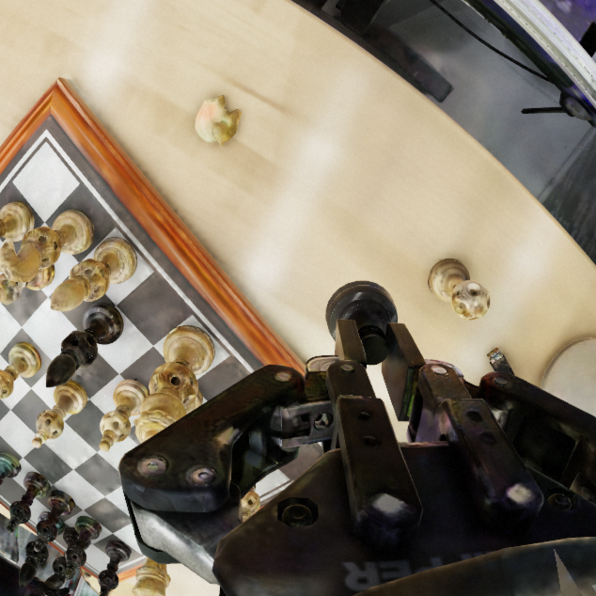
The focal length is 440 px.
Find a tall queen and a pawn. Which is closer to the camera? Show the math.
Tall queen: pixel (181, 352), depth ≈ 28.2 cm
Pawn: pixel (4, 462), depth ≈ 33.2 cm
Comparison: 28.2 < 33.2
Answer: tall queen
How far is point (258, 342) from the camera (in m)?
0.304
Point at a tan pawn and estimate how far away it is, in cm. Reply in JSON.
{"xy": [115, 429], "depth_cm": 26.9}
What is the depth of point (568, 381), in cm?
30.4
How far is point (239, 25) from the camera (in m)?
0.238
